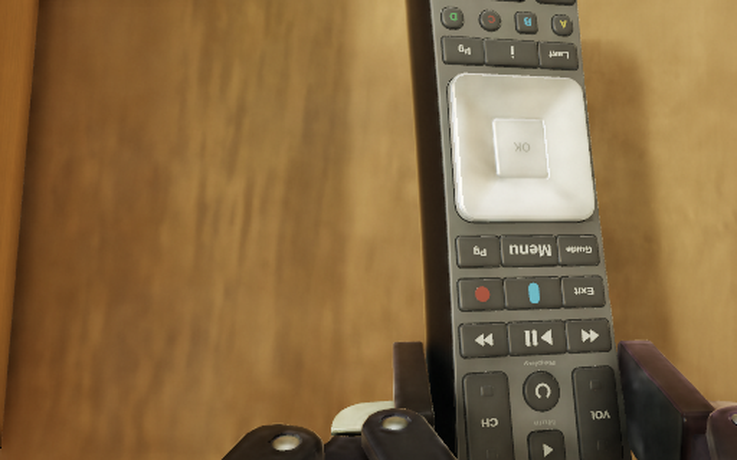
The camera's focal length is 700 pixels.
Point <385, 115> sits 277 mm from the camera.
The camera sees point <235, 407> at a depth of 251 mm.
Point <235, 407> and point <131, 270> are 61 mm apart.
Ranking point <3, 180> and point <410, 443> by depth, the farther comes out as point <3, 180>.
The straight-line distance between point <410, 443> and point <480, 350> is 44 mm.
